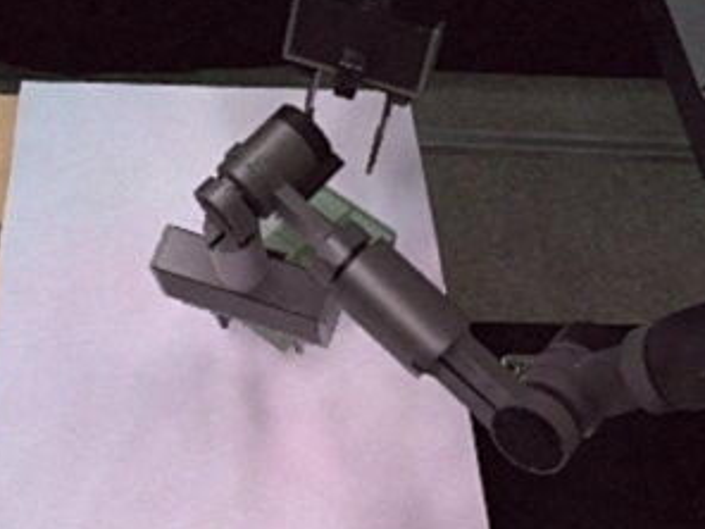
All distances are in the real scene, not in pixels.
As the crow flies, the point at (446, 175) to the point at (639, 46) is 0.52 meters.
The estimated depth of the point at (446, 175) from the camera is 2.27 meters.
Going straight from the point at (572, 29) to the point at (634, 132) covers 0.28 meters.
